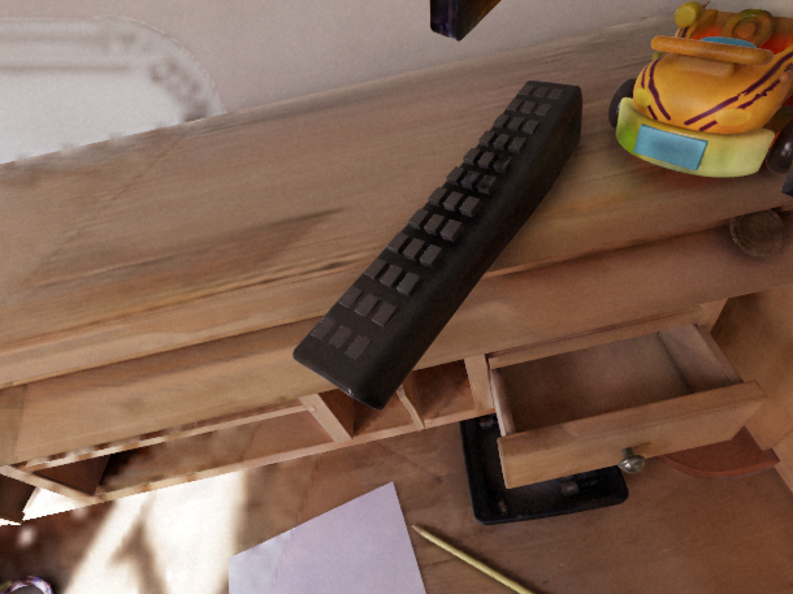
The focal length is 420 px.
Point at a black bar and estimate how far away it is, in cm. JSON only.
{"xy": [399, 332], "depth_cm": 15.9}
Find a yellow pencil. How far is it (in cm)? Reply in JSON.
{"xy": [436, 538], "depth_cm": 49.4}
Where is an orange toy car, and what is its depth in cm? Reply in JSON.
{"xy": [754, 70], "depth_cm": 18.5}
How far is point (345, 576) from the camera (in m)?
0.487
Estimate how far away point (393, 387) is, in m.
0.159
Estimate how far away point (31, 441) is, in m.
0.246
